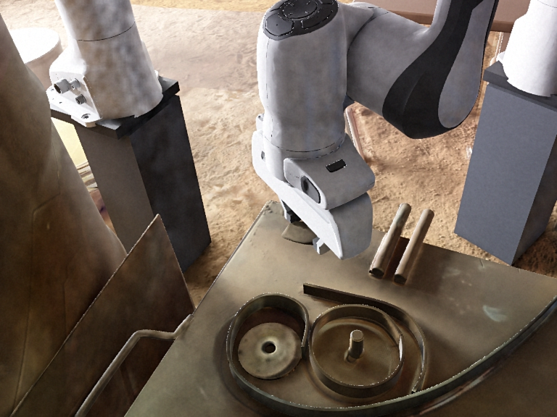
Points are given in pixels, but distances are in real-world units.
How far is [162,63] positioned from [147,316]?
150.1 cm

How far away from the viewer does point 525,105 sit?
926 millimetres

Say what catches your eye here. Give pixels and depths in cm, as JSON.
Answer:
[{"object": "curved metal strip", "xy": [270, 298], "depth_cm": 63.2}, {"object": "short brown rod", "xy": [392, 232], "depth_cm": 69.6}, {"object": "spiral metal strip", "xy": [376, 306], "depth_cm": 62.3}, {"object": "round disc", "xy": [252, 353], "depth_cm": 59.4}]

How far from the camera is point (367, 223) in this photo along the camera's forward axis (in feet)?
1.89

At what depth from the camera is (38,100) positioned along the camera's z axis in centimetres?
54.8

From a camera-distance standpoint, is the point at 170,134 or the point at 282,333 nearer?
the point at 282,333

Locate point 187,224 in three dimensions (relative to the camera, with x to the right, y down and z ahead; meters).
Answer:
(-0.195, 0.033, 1.163)

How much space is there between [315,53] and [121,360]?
39.2 cm

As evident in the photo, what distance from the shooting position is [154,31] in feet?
7.32

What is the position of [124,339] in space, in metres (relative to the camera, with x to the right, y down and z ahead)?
(-0.187, 0.159, 0.659)

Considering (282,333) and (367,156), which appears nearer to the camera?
(282,333)

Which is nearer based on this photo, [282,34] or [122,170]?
[282,34]

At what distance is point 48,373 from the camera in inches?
21.39

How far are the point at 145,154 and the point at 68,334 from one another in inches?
18.28

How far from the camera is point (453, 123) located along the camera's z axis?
51.3 cm

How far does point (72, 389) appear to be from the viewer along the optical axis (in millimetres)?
581

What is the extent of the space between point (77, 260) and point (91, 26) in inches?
16.57

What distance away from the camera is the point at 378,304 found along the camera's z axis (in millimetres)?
619
